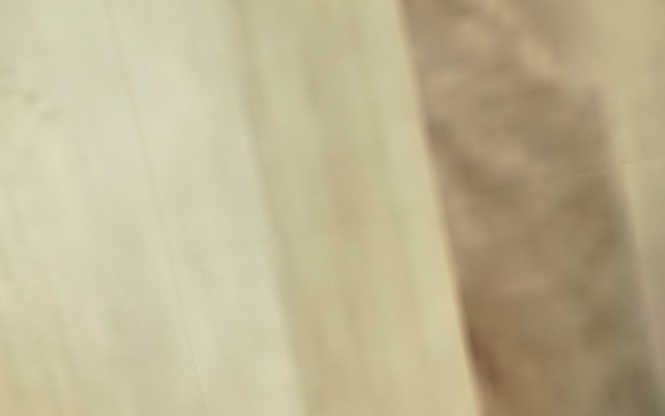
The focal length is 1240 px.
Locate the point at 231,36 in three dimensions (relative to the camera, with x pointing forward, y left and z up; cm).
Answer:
(29.4, 2.4, 4.0)

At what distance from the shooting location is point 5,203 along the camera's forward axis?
0.303 metres

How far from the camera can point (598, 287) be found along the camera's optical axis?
0.300 meters

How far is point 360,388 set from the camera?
30.6cm

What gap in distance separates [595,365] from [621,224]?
0.035 m

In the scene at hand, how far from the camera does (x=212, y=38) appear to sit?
29.5 cm

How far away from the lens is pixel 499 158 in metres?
0.296

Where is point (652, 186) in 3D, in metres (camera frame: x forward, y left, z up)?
(0.296, -0.075, 0.005)

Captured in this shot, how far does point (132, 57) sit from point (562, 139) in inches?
4.08

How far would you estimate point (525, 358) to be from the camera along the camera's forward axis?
303 mm

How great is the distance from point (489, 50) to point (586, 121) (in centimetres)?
2.8

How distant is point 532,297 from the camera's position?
30.1cm

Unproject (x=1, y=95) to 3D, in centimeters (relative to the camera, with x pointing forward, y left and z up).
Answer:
(29.9, 8.0, 2.7)

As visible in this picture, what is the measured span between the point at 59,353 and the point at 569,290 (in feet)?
0.418

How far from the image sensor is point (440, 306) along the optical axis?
30.2 centimetres

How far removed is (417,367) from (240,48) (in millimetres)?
89

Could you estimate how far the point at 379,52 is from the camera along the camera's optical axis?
0.294m

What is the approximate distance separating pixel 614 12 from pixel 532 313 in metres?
0.073
